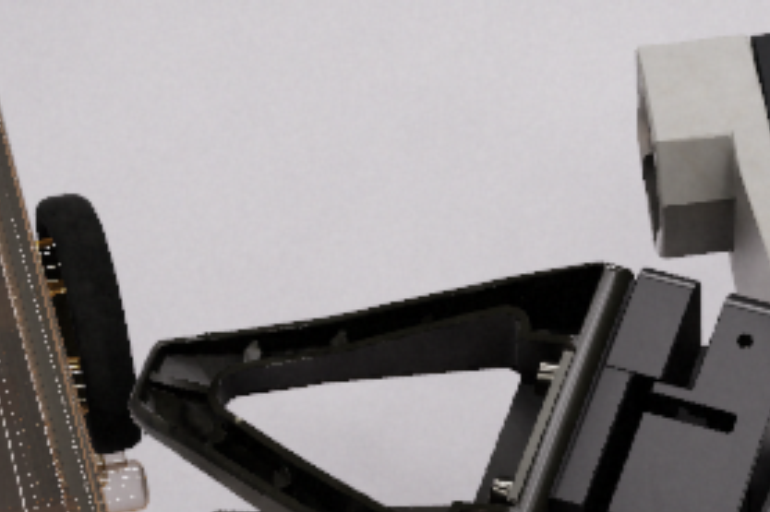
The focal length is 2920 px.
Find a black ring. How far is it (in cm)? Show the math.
Location: (114, 383)
Endpoints: (60, 194), (127, 449)
Size in the image = sqrt((127 - 60)^2 + (449 - 194)^2) = 264 px
Physical size: about 4.5 cm
Distance from the camera = focal length * physical size / size in the image = 2920 * 4.5 / 264 = 49.8 cm
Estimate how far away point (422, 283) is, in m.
0.624
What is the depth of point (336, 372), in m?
0.458
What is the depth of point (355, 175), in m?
0.637
